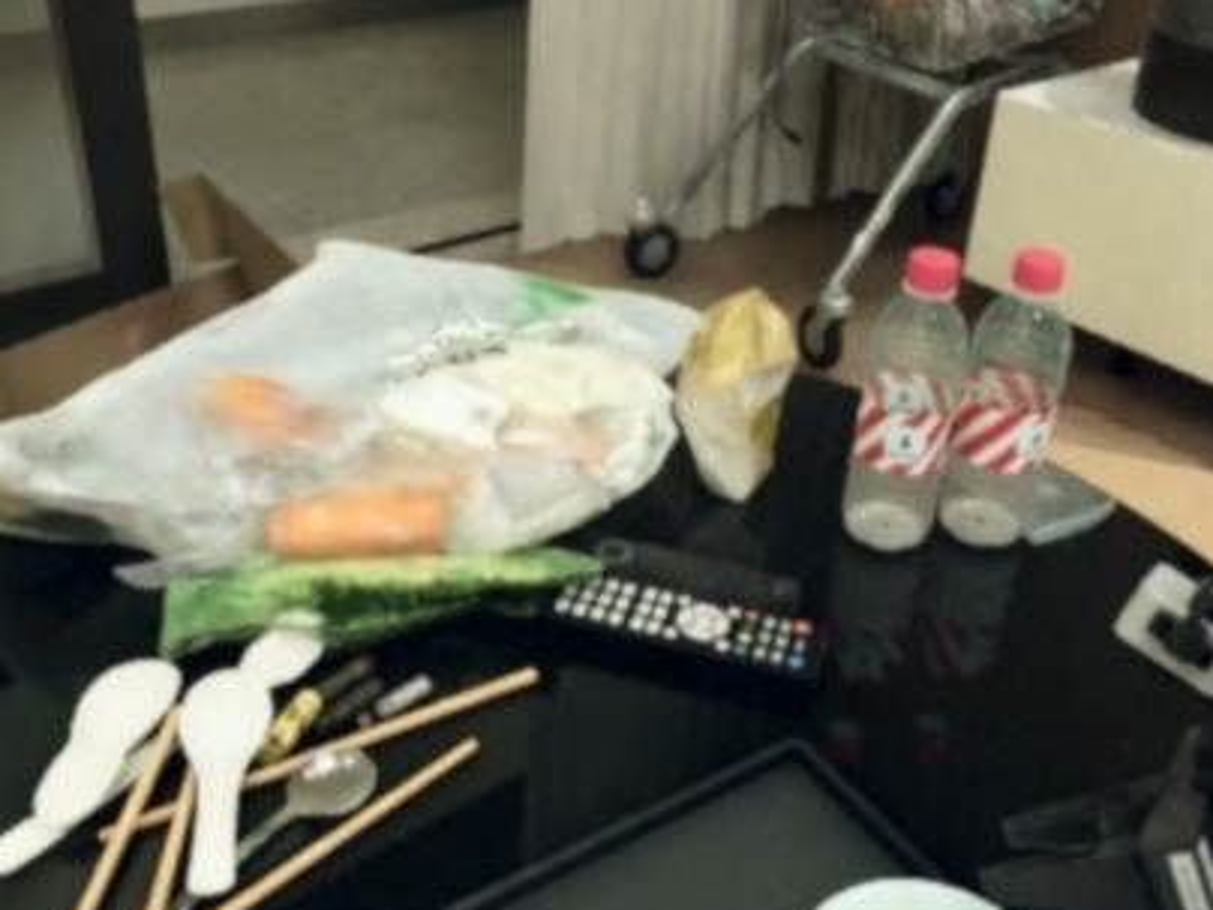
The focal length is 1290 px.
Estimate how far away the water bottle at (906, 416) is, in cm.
81.0
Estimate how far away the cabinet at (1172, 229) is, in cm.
186.8
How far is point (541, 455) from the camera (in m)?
0.776
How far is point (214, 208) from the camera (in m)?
1.814
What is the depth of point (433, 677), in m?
0.736
